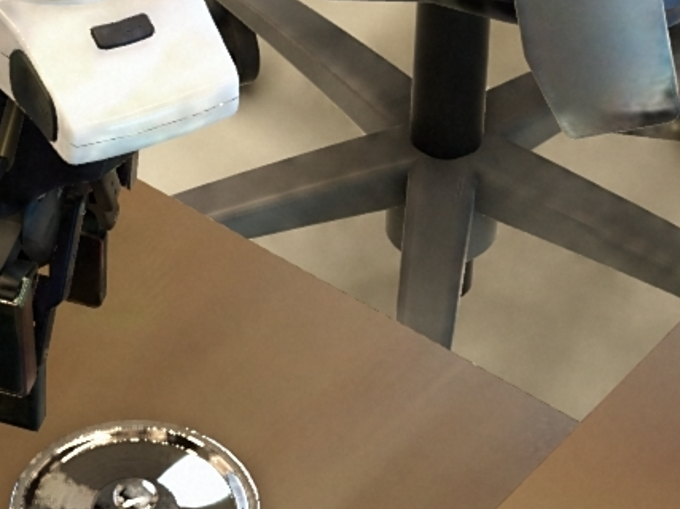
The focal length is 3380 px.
Need depth of the spot at (74,336) from the camera. [m] A rough figure will do. Leave out the unit. 1.4
How far into the scene is the spot at (443,358), counting from the camera, in m? A rough figure will do. Leave out the unit. 1.4
Which is nearer in depth, the spot at (462,498) or the spot at (574,40)? spot at (462,498)
Calculate the distance from the spot at (74,336) to the spot at (462,498). [m] A rough figure will do. Leave out the unit. 0.2
Work out whether the spot at (588,115) or the spot at (539,163) is the more distant one. spot at (539,163)
